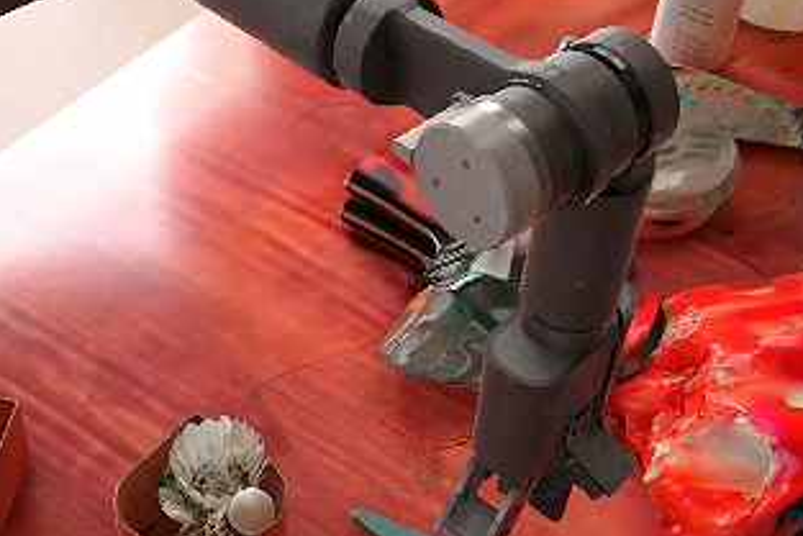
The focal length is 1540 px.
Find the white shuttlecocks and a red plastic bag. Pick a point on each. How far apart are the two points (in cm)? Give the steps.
White shuttlecocks: pixel (234, 439), depth ≈ 97.2 cm
Red plastic bag: pixel (765, 411), depth ≈ 98.4 cm
Difference in the image plane ≈ 33.9 cm
Depth difference = 98.4 - 97.2 = 1.2 cm
Straight-line distance = sqrt(difference in the image plane^2 + depth difference^2) = sqrt(33.9^2 + 1.2^2) = 33.9 cm
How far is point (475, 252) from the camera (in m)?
1.099
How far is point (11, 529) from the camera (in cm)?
101.1
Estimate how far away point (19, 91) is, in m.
2.473
